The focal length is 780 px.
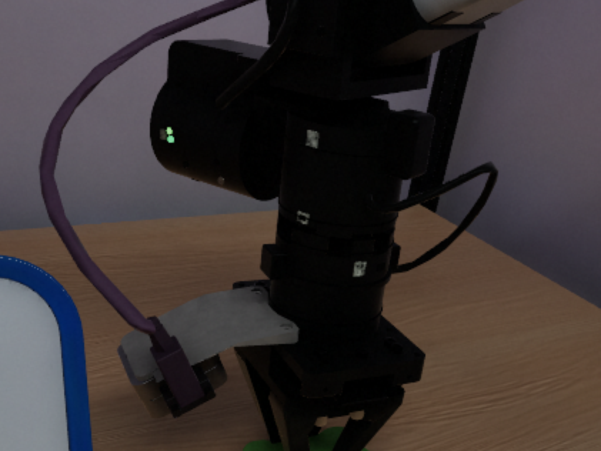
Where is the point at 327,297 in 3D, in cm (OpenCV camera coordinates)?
(1.3, 3.4, 36.1)

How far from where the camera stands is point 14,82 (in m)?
0.694

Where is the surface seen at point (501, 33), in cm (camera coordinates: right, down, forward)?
(22.9, -21.6, 89.1)

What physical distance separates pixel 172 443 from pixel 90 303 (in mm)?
179

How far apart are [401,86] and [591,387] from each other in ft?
1.097

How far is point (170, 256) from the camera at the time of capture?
692mm

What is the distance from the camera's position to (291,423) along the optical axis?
362 millimetres

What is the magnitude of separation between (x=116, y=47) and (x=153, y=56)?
0.037 meters

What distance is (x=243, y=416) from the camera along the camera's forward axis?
1.582 feet

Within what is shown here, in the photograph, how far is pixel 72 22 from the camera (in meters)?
0.700

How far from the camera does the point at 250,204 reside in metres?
0.875

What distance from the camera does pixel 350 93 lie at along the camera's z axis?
0.322 meters

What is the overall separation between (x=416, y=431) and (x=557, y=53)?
0.501 metres

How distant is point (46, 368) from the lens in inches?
7.57

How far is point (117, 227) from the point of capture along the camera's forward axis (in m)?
0.735

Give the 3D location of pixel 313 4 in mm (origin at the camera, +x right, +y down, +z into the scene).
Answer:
(5, -84, 306)
